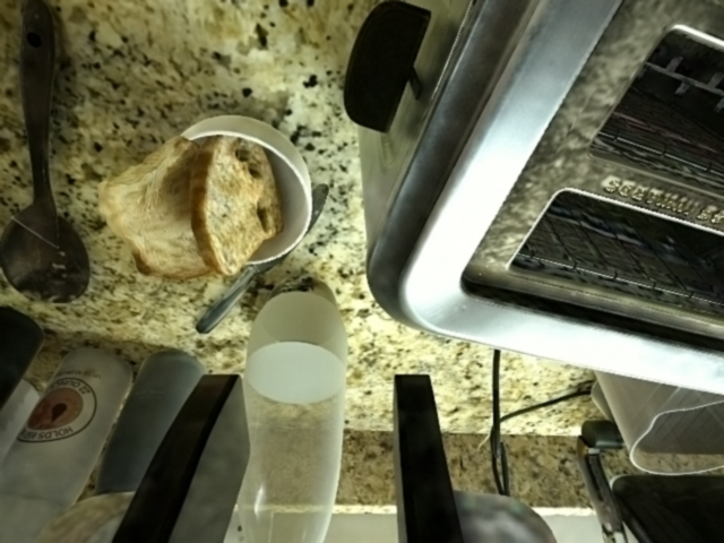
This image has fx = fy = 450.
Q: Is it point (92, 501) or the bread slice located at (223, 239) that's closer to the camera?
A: Point (92, 501).
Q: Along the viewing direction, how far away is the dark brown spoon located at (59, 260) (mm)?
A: Around 404 millimeters.
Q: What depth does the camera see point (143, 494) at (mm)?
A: Around 60 millimeters.
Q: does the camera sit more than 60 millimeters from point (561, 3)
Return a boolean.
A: True
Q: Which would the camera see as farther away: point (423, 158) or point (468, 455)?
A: Point (468, 455).
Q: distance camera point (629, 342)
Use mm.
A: Around 203 millimeters.
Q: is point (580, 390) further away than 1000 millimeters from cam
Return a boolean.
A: False
